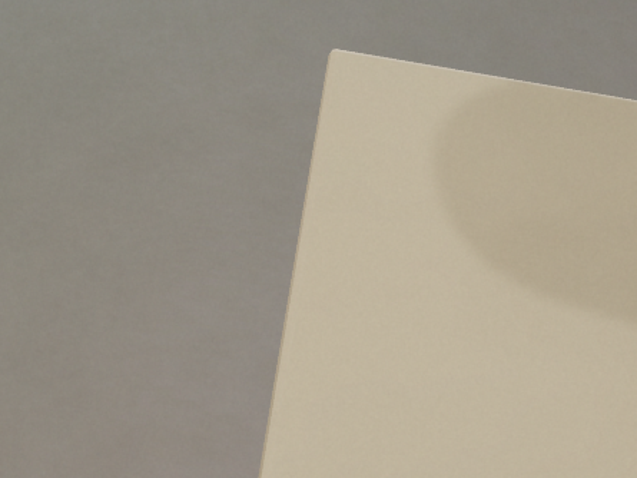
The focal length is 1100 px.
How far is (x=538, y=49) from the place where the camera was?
5.965ft

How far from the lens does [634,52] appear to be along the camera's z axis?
6.056 feet

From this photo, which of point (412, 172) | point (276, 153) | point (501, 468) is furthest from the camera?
point (276, 153)

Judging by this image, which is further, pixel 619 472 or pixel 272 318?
pixel 272 318

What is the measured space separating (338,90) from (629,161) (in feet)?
0.393

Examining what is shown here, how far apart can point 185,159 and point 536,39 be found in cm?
65.7

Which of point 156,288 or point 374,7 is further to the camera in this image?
point 374,7

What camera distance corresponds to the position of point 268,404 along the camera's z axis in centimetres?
129.2

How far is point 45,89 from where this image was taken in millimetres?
1607

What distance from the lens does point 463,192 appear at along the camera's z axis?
41.8 centimetres

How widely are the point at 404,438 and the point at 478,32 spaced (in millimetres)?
1560

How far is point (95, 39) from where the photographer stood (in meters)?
1.695

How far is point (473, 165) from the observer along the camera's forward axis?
0.428 meters

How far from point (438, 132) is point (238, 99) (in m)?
1.228

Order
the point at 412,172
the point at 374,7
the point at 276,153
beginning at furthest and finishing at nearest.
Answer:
the point at 374,7, the point at 276,153, the point at 412,172

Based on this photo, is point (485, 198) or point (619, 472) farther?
point (485, 198)

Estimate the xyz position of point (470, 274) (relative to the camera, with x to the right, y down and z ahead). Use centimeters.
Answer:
(5.4, 1.2, 39.0)

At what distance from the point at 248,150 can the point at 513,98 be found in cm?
113.1

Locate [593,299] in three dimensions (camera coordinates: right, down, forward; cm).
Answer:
(9.7, 2.2, 38.9)

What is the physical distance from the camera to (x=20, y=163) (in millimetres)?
1502

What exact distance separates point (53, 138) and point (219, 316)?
0.384 m

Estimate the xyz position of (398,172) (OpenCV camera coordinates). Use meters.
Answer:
(0.031, -0.025, 0.420)

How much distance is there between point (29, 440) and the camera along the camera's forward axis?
1222mm
